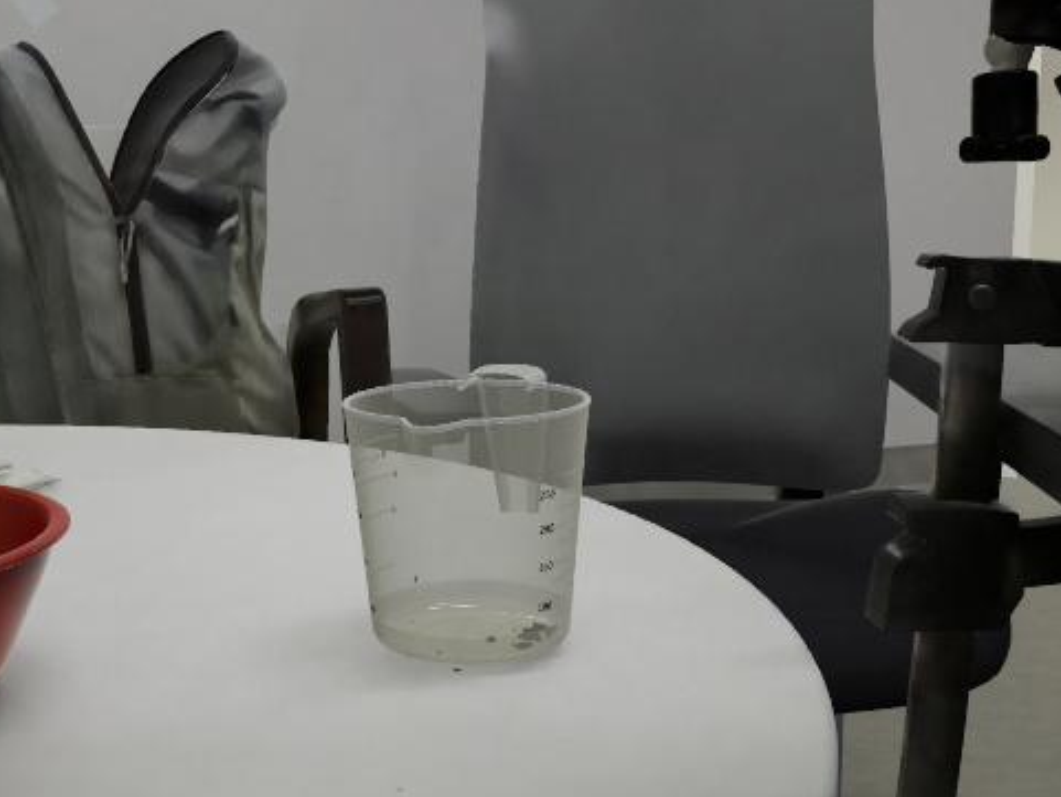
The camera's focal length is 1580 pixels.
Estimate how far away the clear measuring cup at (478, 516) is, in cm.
52.0
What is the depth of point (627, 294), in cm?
169.1
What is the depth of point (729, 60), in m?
1.685
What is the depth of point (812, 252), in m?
1.672
